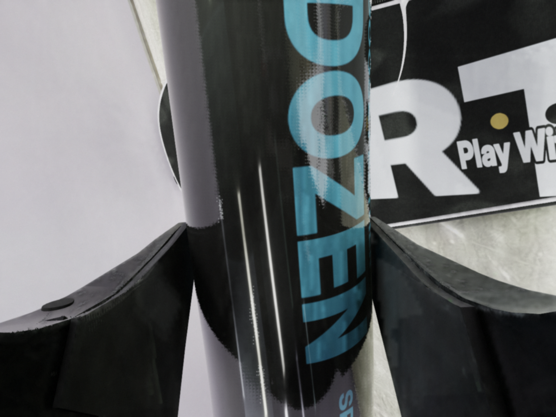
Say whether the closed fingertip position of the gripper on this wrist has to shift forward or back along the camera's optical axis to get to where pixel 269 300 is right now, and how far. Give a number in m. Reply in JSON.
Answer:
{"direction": "back", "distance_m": 0.035}

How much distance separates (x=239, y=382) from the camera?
4.94 inches

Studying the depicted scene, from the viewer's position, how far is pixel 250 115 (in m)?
0.10

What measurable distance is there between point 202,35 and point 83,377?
0.260 ft

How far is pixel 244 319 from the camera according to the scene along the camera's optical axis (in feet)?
0.38

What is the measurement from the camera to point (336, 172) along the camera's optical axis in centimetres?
10.5

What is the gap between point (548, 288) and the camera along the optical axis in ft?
0.93

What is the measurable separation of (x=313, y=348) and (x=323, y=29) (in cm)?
8.8

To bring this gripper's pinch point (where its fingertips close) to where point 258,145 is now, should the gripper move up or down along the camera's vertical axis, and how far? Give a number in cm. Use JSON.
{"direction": "up", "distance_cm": 2.0}

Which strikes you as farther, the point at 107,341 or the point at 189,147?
the point at 189,147

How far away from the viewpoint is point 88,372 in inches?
2.80

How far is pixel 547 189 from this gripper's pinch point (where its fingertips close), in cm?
19.5

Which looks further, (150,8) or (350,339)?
(150,8)

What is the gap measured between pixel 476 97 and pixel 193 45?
214 mm

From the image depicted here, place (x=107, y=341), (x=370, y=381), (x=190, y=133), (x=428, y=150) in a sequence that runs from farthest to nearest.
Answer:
1. (x=428, y=150)
2. (x=370, y=381)
3. (x=190, y=133)
4. (x=107, y=341)

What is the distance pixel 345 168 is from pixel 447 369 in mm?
55

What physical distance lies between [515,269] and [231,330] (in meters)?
0.26

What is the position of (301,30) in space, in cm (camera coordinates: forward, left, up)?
(9.2, -0.6, 4.2)

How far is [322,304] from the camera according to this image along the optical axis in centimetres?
11.3

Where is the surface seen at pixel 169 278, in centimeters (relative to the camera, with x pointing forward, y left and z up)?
(12.0, 3.4, -2.2)

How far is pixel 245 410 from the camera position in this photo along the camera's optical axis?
128 millimetres

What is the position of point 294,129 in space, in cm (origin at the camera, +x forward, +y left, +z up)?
(9.8, -0.4, 2.0)

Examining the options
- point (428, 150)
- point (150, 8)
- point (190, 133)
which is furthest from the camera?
point (150, 8)

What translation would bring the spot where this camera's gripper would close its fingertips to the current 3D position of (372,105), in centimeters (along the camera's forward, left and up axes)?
(15.2, -7.3, 8.4)

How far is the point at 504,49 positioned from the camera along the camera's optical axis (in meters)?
0.23

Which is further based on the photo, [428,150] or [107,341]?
[428,150]

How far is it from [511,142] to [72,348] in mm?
264
